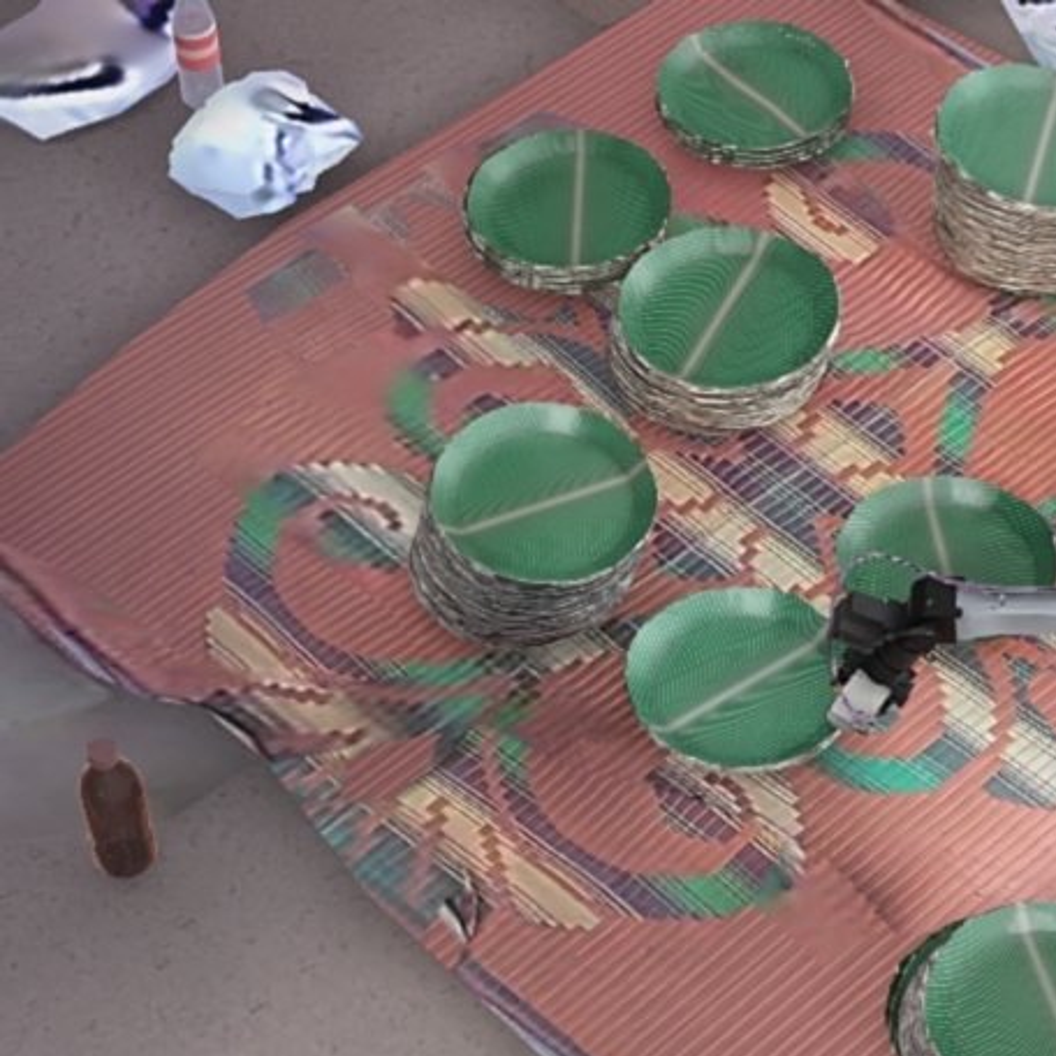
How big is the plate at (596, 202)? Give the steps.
Real size ≈ 31.8 cm
Edges: (467, 200), (671, 200)
Size in pixels = 671 - 467 = 204 px
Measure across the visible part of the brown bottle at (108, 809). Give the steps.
Real size ≈ 8.1 cm
Edges: (83, 815), (145, 801)
Size in pixels = √((145 - 83)² + (815 - 801)²) = 64 px
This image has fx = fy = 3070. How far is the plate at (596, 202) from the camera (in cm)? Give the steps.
Depth = focal length · real size / size in pixels = 3070 · 31.8 / 204 = 478.6 cm
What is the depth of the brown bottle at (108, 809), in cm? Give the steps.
Depth = focal length · real size / size in pixels = 3070 · 8.1 / 64 = 388.5 cm
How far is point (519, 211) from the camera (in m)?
4.818
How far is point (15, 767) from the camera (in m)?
4.207
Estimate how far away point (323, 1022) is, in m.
3.937
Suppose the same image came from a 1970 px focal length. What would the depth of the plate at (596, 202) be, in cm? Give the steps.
Depth = focal length · real size / size in pixels = 1970 · 31.8 / 204 = 307.1 cm
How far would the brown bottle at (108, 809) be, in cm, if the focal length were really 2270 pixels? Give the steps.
Depth = focal length · real size / size in pixels = 2270 · 8.1 / 64 = 287.3 cm
